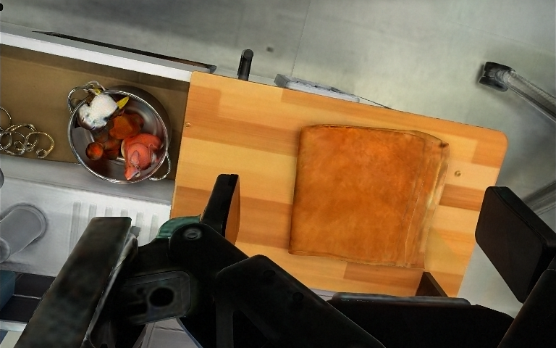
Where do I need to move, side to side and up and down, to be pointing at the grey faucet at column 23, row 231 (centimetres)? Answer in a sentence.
Go 31.5 cm left and 18.4 cm down.
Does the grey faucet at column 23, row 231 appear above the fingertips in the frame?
No.
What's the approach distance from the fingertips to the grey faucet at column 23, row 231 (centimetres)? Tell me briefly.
About 25.6 cm.
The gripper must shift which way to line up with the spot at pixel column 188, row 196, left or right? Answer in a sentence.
The answer is left.
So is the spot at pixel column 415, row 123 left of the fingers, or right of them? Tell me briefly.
Confirmed: right.
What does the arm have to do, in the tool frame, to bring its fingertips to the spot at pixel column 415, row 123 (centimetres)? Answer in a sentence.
You'd move 12.7 cm right, 9.3 cm down and 36.8 cm forward.
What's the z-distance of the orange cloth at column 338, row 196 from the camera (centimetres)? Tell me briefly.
Around 54.7 cm.
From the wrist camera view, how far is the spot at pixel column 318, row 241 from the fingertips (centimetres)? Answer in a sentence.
I'd put it at 40.2 cm.
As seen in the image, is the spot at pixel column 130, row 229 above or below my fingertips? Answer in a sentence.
The spot at pixel column 130, row 229 appears below the fingertips in the image.
